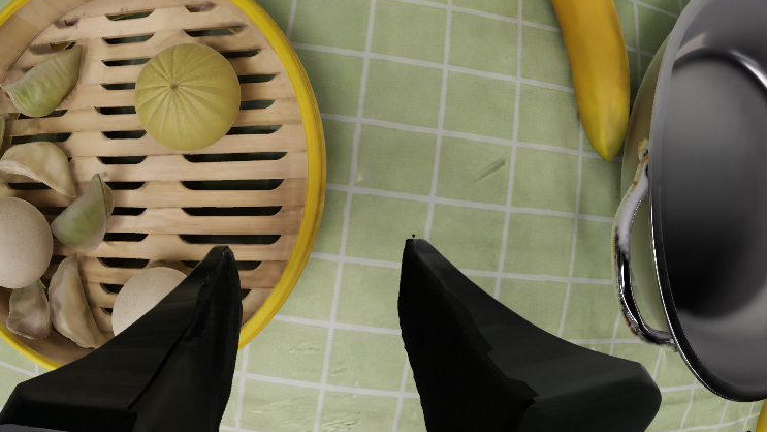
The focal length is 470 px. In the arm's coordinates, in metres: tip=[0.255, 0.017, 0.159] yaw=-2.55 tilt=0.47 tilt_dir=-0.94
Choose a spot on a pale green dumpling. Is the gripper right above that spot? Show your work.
Pale green dumpling: pixel (58, 82)
Where the gripper would land: (325, 229)
Error right in the picture ≈ -0.145 m
Error up in the picture ≈ 0.082 m
Picture right, in the arm's axes = (cos(yaw), sin(yaw)) = (cos(-2.55), sin(-2.55)) = (-0.830, -0.558)
Picture up, in the arm's axes = (-sin(yaw), cos(yaw)) = (0.558, -0.830)
Move = error right × picture right + error up × picture up = -0.145 × (-0.830, -0.558) + 0.082 × (0.558, -0.830) = (0.166, 0.013) m
Target = tip + move = (0.255, 0.017) + (0.166, 0.013) = (0.421, 0.030) m
Distance to move = √(0.166² + 0.013²) = 0.167 m
Lined up (within 0.02 m)? 0.167 ≥ 0.02, so no
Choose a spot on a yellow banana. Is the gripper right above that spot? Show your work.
Yellow banana: pixel (599, 92)
Where the gripper would land: (325, 229)
Error right in the picture ≈ 0.159 m
Error up in the picture ≈ 0.073 m
Picture right, in the arm's axes = (cos(yaw), sin(yaw)) = (cos(-2.55), sin(-2.55)) = (-0.830, -0.558)
Picture up, in the arm's axes = (-sin(yaw), cos(yaw)) = (0.558, -0.830)
Move = error right × picture right + error up × picture up = 0.159 × (-0.830, -0.558) + 0.073 × (0.558, -0.830) = (-0.091, -0.149) m
Target = tip + move = (0.255, 0.017) + (-0.091, -0.149) = (0.164, -0.132) m
Distance to move = √((-0.091)² + (-0.149)²) = 0.175 m
Lined up (within 0.02 m)? 0.175 ≥ 0.02, so no
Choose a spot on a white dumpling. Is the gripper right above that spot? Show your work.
White dumpling: pixel (67, 296)
Where the gripper would land: (325, 229)
Error right in the picture ≈ -0.137 m
Error up in the picture ≈ -0.033 m
Picture right, in the arm's axes = (cos(yaw), sin(yaw)) = (cos(-2.55), sin(-2.55)) = (-0.830, -0.558)
Picture up, in the arm's axes = (-sin(yaw), cos(yaw)) = (0.558, -0.830)
Move = error right × picture right + error up × picture up = -0.137 × (-0.830, -0.558) + (-0.033) × (0.558, -0.830) = (0.095, 0.104) m
Target = tip + move = (0.255, 0.017) + (0.095, 0.104) = (0.350, 0.121) m
Distance to move = √(0.095² + 0.104²) = 0.141 m
Lined up (within 0.02 m)? 0.141 ≥ 0.02, so no
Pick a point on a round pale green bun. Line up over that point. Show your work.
Round pale green bun: pixel (205, 94)
Where the gripper would land: (325, 229)
Error right in the picture ≈ -0.052 m
Error up in the picture ≈ 0.065 m
Picture right, in the arm's axes = (cos(yaw), sin(yaw)) = (cos(-2.55), sin(-2.55)) = (-0.830, -0.558)
Picture up, in the arm's axes = (-sin(yaw), cos(yaw)) = (0.558, -0.830)
Move = error right × picture right + error up × picture up = -0.052 × (-0.830, -0.558) + 0.065 × (0.558, -0.830) = (0.079, -0.025) m
Target = tip + move = (0.255, 0.017) + (0.079, -0.025) = (0.334, -0.008) m
Distance to move = √(0.079² + (-0.025)²) = 0.083 m
Lined up before moving (within 0.02 m)? 0.083 ≥ 0.02, so no
